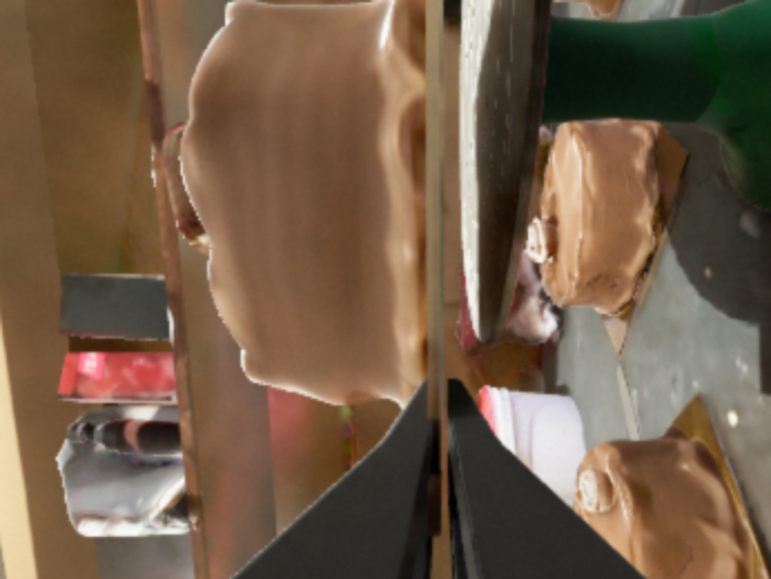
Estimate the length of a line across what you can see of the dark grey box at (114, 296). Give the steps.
True size ~ 8.3 cm
Endpoints: (114, 273), (114, 338)
Size in pixels = 338 - 273 = 65 px
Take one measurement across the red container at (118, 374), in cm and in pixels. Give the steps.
True size ~ 6.5 cm
Endpoints: (118, 352), (118, 402)
Size in pixels = 402 - 352 = 50 px
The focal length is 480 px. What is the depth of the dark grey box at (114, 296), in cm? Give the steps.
Depth = focal length * true size / size in pixels = 480 * 8.3 / 65 = 61.3 cm
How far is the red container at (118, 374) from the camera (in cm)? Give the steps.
Depth = focal length * true size / size in pixels = 480 * 6.5 / 50 = 62.4 cm
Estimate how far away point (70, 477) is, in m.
0.671
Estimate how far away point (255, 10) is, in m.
0.126
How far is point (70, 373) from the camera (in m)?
0.613
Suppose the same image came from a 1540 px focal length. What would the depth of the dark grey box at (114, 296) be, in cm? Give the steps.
Depth = focal length * true size / size in pixels = 1540 * 8.3 / 65 = 196.6 cm
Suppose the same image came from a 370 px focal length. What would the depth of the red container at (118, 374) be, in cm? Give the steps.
Depth = focal length * true size / size in pixels = 370 * 6.5 / 50 = 48.1 cm
